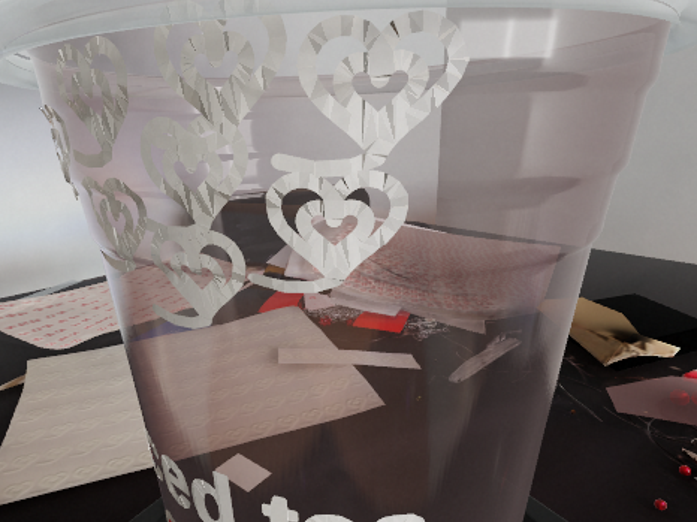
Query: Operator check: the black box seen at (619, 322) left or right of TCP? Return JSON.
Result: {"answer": "right"}
